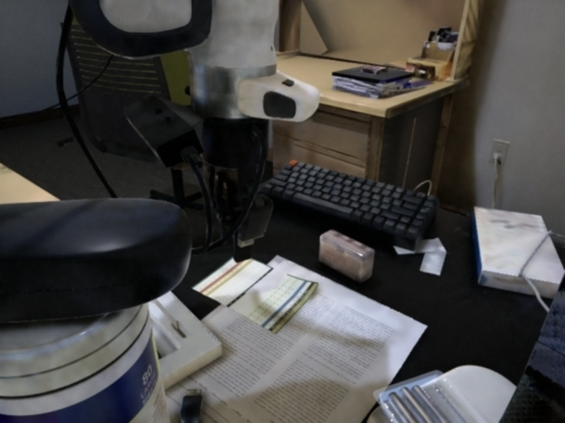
What distance separates the printed sheet @ (275, 263) from the small rectangular box @ (342, 257), in mm? Answer: 99
Between the black glasses case @ (65, 263) and the striped printed card @ (272, 305), which is at greater depth? Answer: striped printed card
How far away does the printed sheet @ (275, 263) sit from the point where this was shot, in mm? Answer: 611
Who is nearer to the camera, the gray keyboard @ (356, 213) or the point at (68, 23)? Answer: point at (68, 23)
At what distance from the camera does the small rectangular box @ (342, 257) appear, in mm? Answer: 589
What is the distance between the camera and the paper slip @ (433, 266), in mm? Answer: 620
